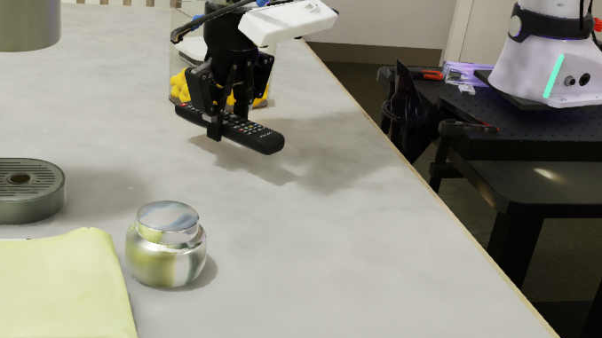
Input: Need the closer of the yellow-green cloth @ (77, 326) and the silver round jar lid @ (157, 215) to the camera.
Output: yellow-green cloth
Input: Is pixel (299, 329) less than 30 centimeters from the camera?
Output: No.
Input: For this image, determine the depth of the black remote control @ (265, 145). In cm, please. Digits only.
Output: 90.1
